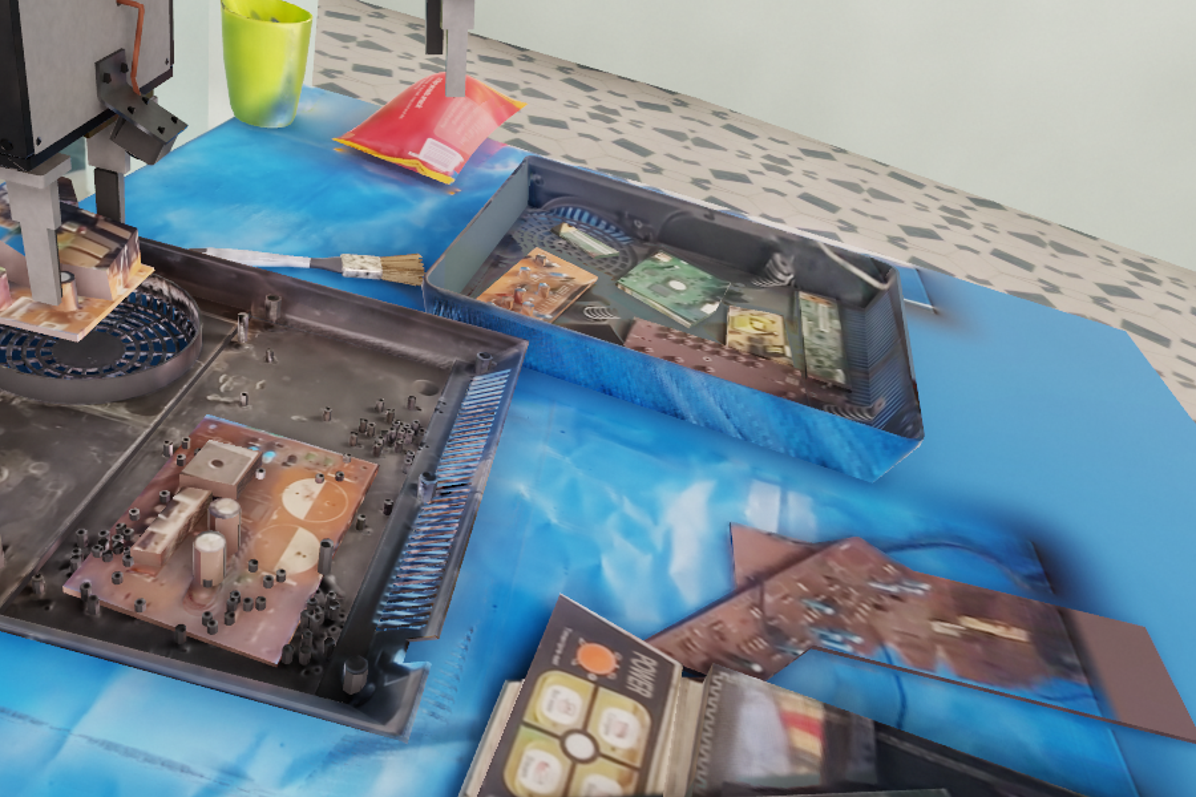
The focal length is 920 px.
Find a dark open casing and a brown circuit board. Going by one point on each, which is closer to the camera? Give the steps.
Dark open casing: pixel (599, 207), depth ≈ 83.9 cm
Brown circuit board: pixel (1021, 639), depth ≈ 51.5 cm
Comparison: 51.5 < 83.9
Closer to the camera: brown circuit board
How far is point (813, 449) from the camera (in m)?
0.608
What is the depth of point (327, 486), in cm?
48.3
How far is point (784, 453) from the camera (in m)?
0.620
